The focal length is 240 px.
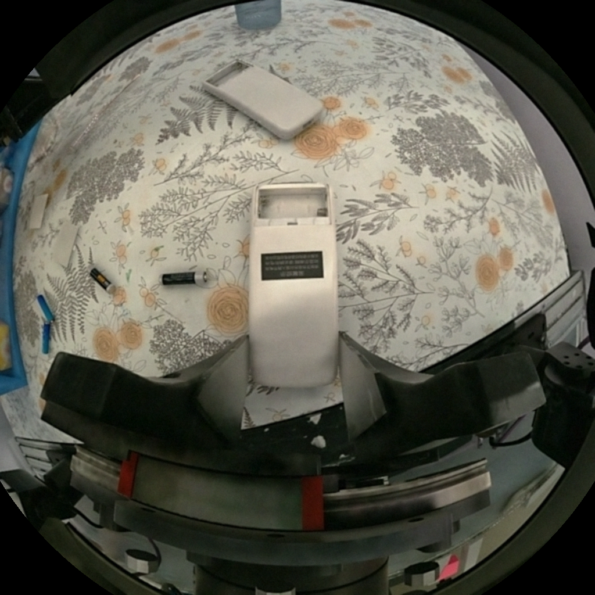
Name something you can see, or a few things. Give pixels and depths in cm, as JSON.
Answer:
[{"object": "translucent screwdriver", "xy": [76, 145], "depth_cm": 17.2}, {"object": "dark battery", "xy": [192, 277], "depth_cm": 18.0}, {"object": "white remote control", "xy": [278, 269], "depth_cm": 14.2}]

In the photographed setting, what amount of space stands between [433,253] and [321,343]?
142 millimetres

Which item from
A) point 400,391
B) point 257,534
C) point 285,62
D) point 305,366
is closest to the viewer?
point 257,534

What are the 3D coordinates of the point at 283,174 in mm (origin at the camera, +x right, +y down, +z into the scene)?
(-12, -107, 190)

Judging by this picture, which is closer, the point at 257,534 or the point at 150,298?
the point at 257,534

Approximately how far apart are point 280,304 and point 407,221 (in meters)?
0.142

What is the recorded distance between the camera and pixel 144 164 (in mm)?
185

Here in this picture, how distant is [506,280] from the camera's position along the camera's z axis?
0.658ft

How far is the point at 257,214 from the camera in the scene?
14.8 centimetres

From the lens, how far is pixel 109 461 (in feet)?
0.089

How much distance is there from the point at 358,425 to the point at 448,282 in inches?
6.73

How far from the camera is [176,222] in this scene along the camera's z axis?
18.8cm

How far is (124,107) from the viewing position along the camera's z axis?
7.09 inches

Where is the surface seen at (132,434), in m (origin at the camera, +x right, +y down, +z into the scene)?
(-0.025, 0.021, 0.026)

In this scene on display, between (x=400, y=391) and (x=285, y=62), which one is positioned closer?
(x=400, y=391)

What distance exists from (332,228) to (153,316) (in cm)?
16.9

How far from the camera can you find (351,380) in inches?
4.29

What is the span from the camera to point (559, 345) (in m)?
0.124
